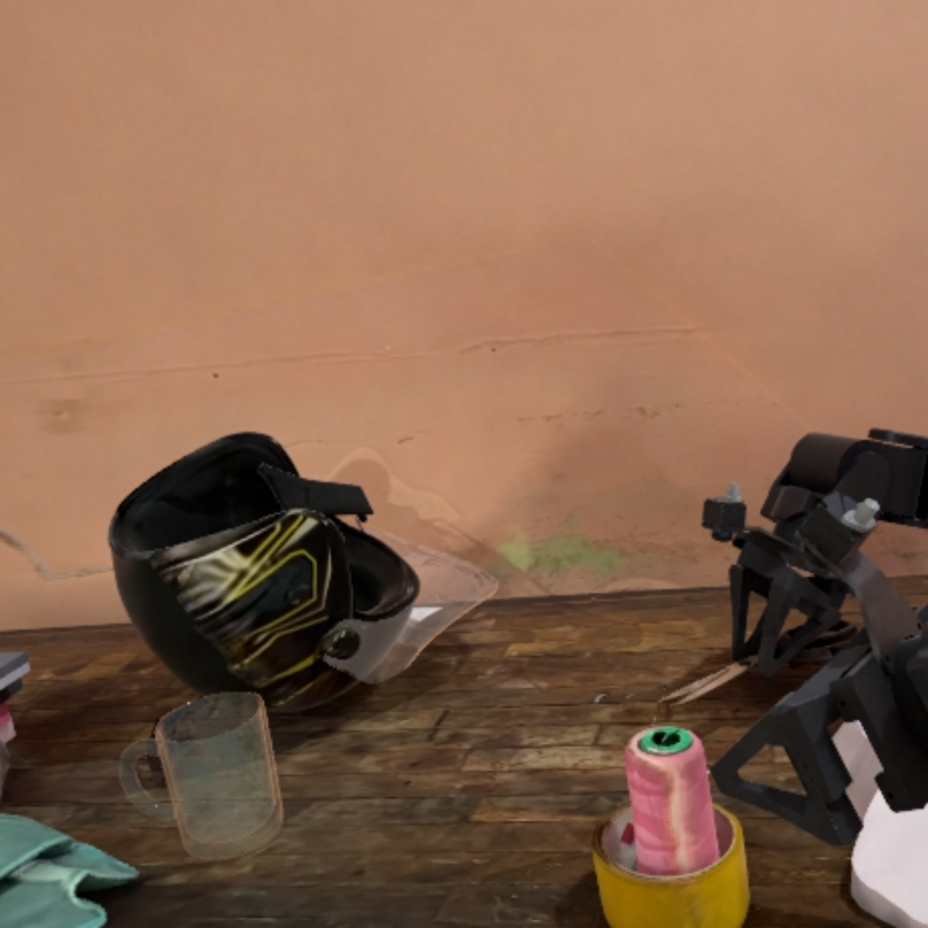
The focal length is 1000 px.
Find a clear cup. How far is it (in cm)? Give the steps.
Position in the image: (214, 822)
Endpoints: (185, 704), (213, 859)
Size in pixels = √((213 - 185)² + (859 - 704)²) = 158 px
Real size ≈ 11.6 cm
Depth = focal length × real size / size in pixels = 1000 × 11.6 / 158 = 73.4 cm
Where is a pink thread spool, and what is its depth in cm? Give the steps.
Position in the image: (678, 773)
Endpoints: (631, 805), (709, 796)
Size in pixels = √((709 - 631)² + (805 - 796)²) = 79 px
Real size ≈ 4.7 cm
Depth = focal length × real size / size in pixels = 1000 × 4.7 / 79 = 59.5 cm
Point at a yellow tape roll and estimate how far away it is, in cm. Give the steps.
Position in the image: (678, 920)
Endpoints: (597, 883), (746, 868)
Size in pixels = √((746 - 597)² + (883 - 868)²) = 150 px
Real size ≈ 9.0 cm
Depth = focal length × real size / size in pixels = 1000 × 9.0 / 150 = 60.0 cm
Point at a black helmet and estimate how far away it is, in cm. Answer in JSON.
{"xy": [233, 588], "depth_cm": 81.3}
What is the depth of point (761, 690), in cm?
88.0
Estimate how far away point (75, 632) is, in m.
1.276
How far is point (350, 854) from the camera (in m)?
0.724
